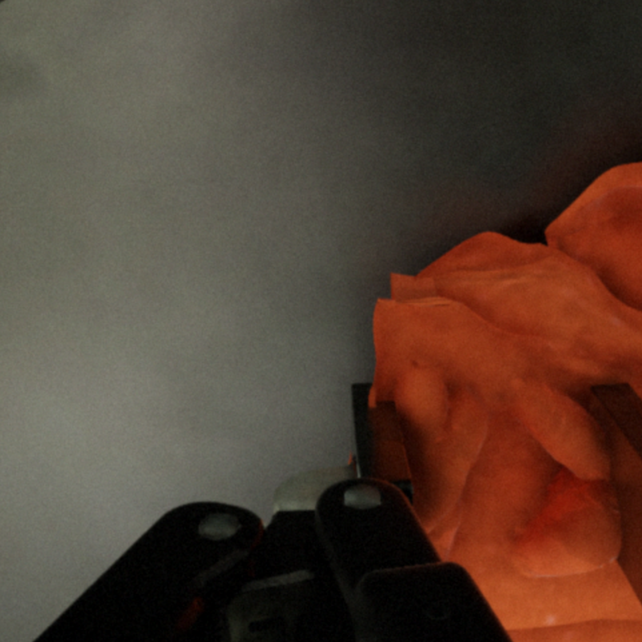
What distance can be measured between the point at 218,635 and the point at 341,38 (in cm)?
10.0

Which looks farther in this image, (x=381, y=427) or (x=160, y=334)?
(x=160, y=334)

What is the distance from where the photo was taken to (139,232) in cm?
17.9

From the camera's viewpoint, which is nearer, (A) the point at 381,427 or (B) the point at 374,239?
(A) the point at 381,427

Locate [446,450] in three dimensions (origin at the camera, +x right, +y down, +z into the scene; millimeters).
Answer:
(19, 20, 151)

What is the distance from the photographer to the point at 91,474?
0.640 feet

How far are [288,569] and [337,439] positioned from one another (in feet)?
0.237

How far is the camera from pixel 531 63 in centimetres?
16.9

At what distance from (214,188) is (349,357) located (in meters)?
0.040

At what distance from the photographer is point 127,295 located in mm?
183

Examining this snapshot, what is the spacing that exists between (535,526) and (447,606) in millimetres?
68

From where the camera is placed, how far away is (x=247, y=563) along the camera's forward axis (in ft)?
0.380

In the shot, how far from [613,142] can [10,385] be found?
120 mm

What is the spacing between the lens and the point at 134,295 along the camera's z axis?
7.19 inches

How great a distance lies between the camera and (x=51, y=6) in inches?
6.52

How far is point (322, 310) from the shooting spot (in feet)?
0.602

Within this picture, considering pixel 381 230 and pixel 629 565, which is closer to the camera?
pixel 629 565

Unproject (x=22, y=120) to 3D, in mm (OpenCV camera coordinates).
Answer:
(-52, -35, 172)

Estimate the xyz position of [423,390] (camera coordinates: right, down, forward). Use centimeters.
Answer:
(1.6, 1.1, 15.5)

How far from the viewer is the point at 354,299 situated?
0.599ft
